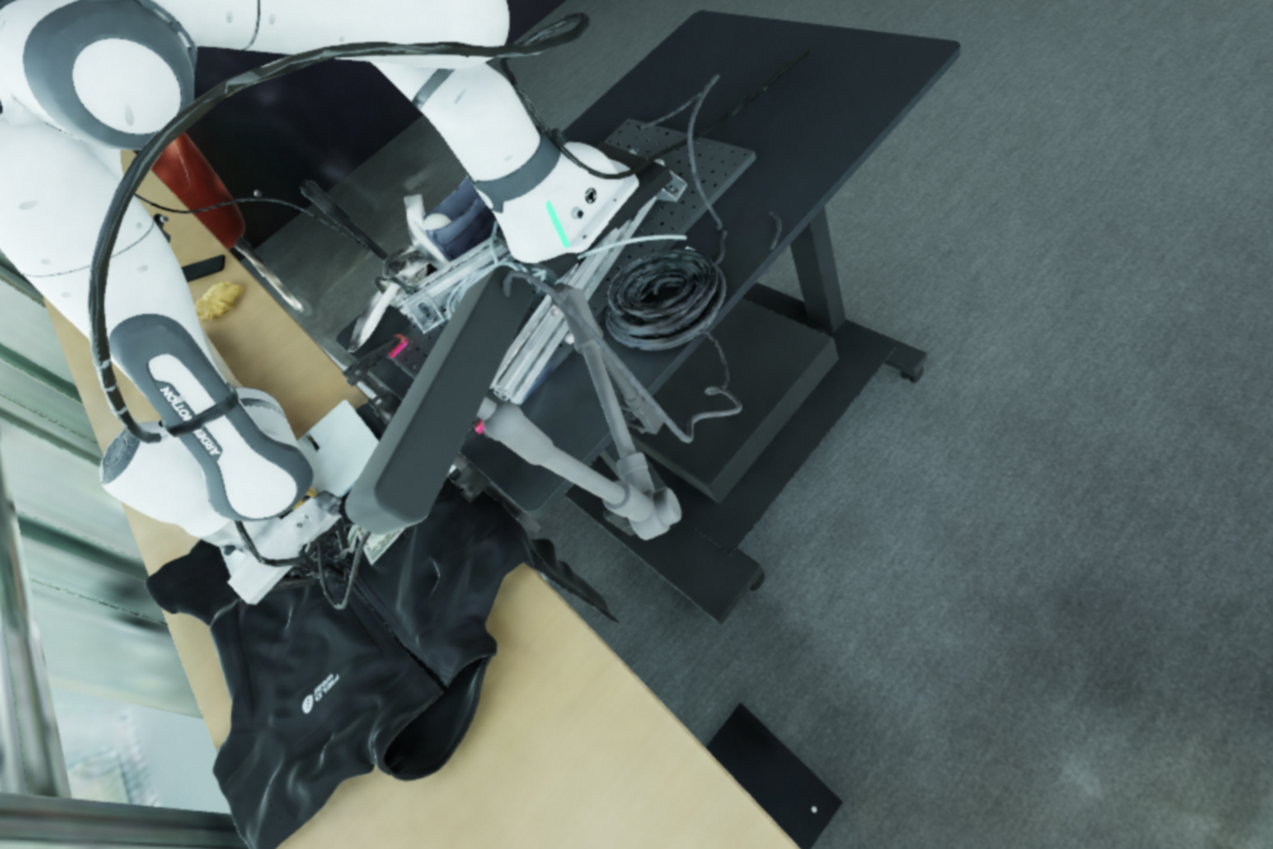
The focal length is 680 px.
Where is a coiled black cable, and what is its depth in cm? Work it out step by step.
Location: (639, 277)
Edge pixels: (608, 299), (724, 299)
Apparent size = 724 - 608 = 116 px
Physical size ≈ 15.9 cm
Distance from the camera = focal length * physical size / apparent size = 680 * 15.9 / 116 = 93.2 cm
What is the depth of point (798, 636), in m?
1.464
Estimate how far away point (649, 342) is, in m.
0.907
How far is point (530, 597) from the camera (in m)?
0.918
